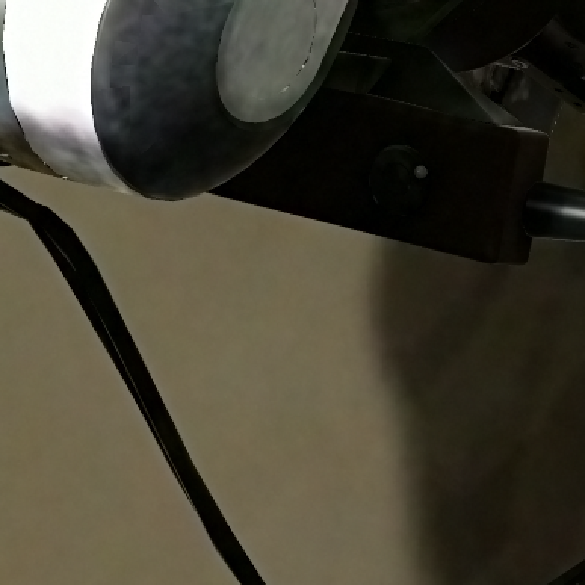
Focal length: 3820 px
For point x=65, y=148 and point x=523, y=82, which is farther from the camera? point x=523, y=82
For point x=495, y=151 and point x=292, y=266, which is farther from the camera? point x=292, y=266
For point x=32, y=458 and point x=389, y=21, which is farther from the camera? point x=32, y=458
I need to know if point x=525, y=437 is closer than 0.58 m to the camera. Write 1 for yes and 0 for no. 0
